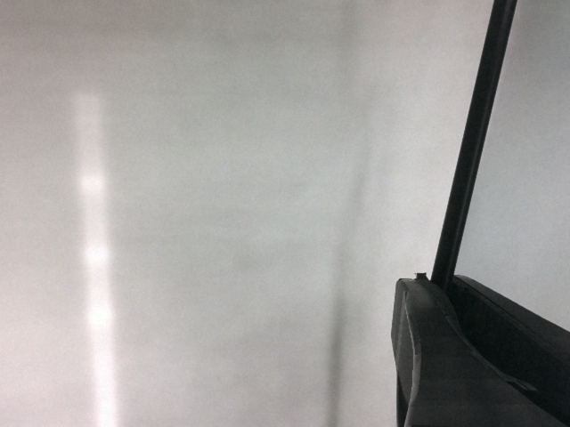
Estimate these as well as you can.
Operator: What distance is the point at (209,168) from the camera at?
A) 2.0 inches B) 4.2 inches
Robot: B) 4.2 inches
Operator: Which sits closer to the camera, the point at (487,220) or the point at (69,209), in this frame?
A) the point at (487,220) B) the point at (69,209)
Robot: B) the point at (69,209)
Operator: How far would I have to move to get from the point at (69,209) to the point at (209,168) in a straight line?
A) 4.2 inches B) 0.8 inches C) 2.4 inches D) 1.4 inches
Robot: D) 1.4 inches
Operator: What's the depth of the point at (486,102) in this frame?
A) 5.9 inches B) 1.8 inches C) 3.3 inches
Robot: C) 3.3 inches
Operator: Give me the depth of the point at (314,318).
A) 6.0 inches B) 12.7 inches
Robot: A) 6.0 inches
